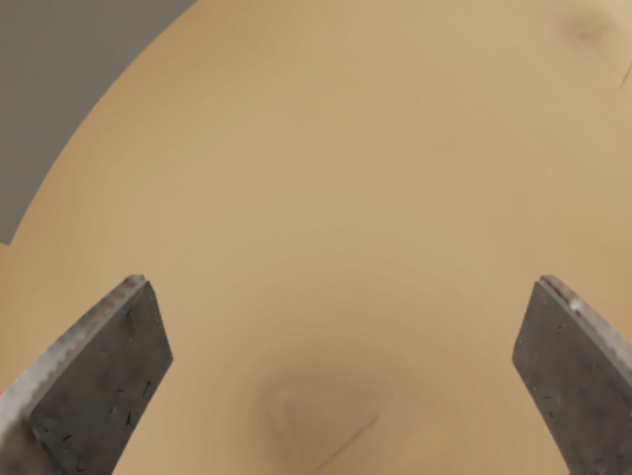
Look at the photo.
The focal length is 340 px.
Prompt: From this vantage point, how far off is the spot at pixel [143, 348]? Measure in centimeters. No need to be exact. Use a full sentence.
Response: The depth of the spot at pixel [143, 348] is 7 centimeters.

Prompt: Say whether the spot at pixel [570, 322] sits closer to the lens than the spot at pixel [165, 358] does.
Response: yes

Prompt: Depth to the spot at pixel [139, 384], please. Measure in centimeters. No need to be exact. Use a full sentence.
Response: The image puts the spot at pixel [139, 384] at a depth of 6 centimeters.

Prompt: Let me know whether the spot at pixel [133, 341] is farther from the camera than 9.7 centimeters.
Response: no

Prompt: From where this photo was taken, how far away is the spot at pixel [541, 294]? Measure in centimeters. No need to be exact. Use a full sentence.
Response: From the viewpoint of this photo, the spot at pixel [541, 294] is 6 centimeters away.

